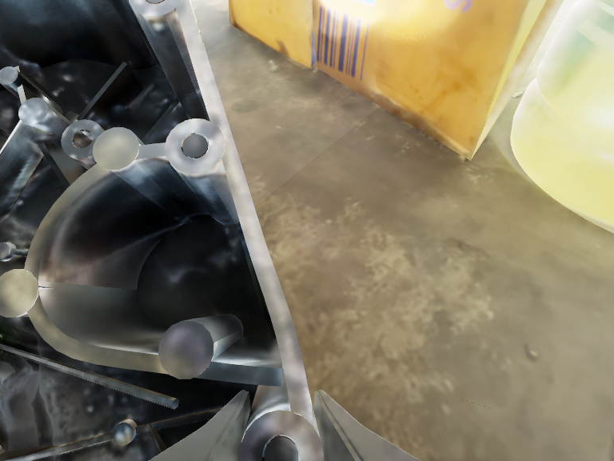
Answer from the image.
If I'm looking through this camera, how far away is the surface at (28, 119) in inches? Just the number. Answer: 5.4
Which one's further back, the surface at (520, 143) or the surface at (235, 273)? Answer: surface at (520, 143)
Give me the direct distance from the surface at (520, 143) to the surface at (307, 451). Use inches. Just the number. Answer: 18.1
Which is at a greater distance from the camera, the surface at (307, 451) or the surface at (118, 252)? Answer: surface at (118, 252)
